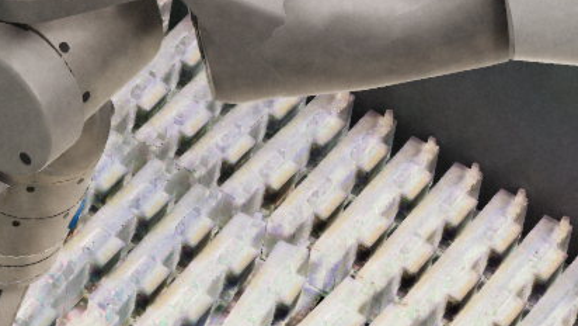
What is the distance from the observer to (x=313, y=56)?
2.064 m

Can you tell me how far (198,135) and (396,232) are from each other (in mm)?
103

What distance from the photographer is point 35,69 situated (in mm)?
2051

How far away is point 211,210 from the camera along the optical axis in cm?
242.0

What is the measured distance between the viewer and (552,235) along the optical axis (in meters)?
2.433

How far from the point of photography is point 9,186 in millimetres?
2114

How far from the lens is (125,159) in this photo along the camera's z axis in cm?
244.0

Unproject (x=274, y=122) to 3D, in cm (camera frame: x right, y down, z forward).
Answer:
(-0.7, -1.8, 246.9)

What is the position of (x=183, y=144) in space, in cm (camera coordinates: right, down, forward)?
(-4.7, -0.8, 245.7)

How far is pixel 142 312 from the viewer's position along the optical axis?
7.843ft

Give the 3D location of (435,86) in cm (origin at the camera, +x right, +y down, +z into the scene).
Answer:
(6.5, -3.4, 244.6)

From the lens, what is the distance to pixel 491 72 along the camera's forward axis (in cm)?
241.9

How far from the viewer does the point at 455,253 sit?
242.1 cm

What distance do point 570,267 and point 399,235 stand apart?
7.7 centimetres

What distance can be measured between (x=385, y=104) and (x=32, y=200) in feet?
1.256
